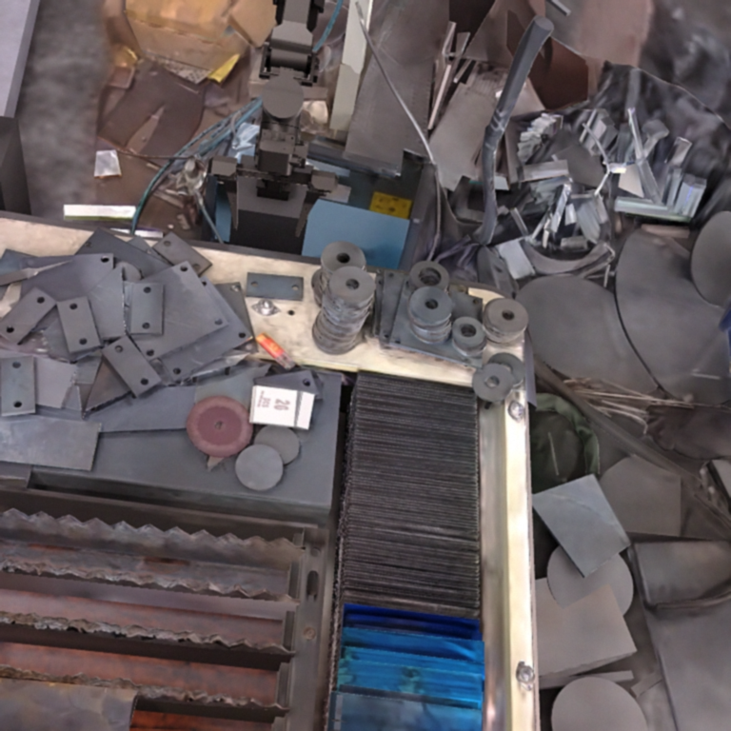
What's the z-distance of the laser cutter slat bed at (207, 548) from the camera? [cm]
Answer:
That's 163cm.
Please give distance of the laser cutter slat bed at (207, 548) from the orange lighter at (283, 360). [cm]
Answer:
About 34cm, straight-line.
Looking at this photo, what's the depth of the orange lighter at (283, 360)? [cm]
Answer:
The orange lighter at (283, 360) sits about 176cm away.
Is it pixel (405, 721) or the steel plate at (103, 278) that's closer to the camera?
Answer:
I'd say pixel (405, 721).
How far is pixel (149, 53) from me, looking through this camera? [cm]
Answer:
326cm.
